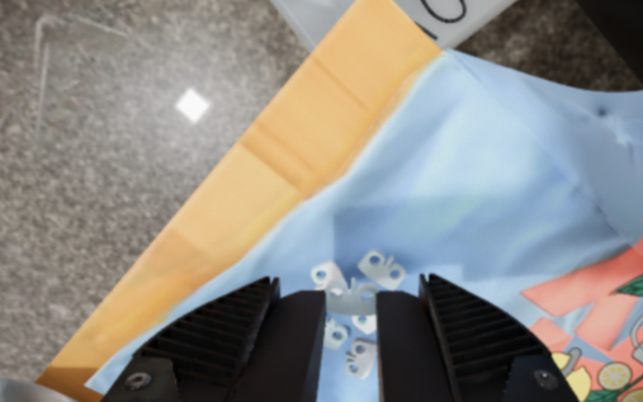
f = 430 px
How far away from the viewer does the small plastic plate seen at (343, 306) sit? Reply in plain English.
From the viewpoint of this photo, the small plastic plate seen at (343, 306) is 0.141 metres away.
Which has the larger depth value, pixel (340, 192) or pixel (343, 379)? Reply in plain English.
Looking at pixel (340, 192) and pixel (343, 379), the one further back is pixel (343, 379).
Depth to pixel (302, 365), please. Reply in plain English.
The distance from the camera to pixel (302, 365) is 0.097 metres.
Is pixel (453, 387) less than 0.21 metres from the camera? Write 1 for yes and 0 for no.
1
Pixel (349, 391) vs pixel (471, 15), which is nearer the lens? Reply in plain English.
In this photo, of pixel (349, 391) and pixel (471, 15), the one closer to the camera is pixel (349, 391).
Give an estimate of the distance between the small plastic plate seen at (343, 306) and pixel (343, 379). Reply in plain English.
Going straight from the small plastic plate seen at (343, 306) to pixel (343, 379) covers 0.064 metres.
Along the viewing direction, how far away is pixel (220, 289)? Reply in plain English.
Judging by eye, pixel (220, 289) is 0.174 metres from the camera.
